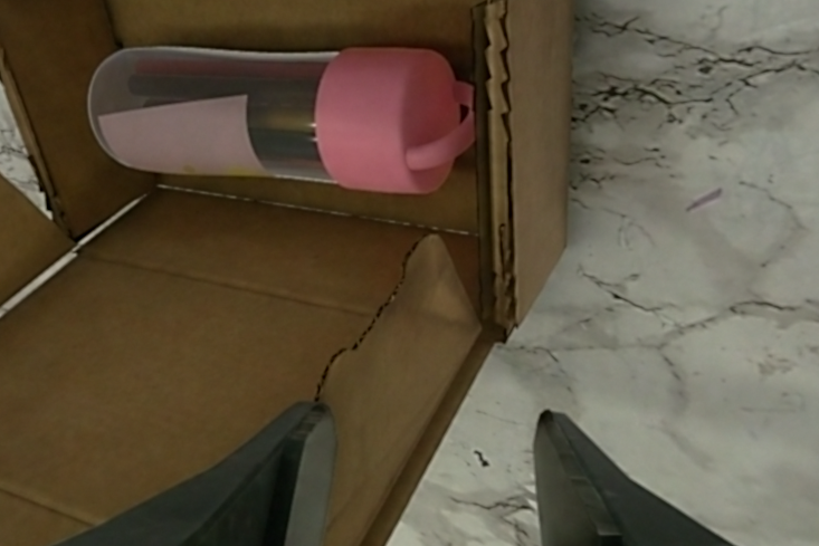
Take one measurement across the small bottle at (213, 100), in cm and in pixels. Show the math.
True size ~ 4.0 cm
Edges: (211, 175), (215, 50)
Size in pixels = sqrt((215 - 211)**2 + (175 - 50)**2) = 125 px
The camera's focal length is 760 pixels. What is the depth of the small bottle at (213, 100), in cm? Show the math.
Distance from the camera = focal length * true size / size in pixels = 760 * 4.0 / 125 = 24.3 cm
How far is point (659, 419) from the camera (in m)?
0.279
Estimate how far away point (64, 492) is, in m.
0.199
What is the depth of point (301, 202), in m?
0.295
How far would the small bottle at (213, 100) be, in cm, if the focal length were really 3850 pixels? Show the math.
Distance from the camera = focal length * true size / size in pixels = 3850 * 4.0 / 125 = 123.2 cm
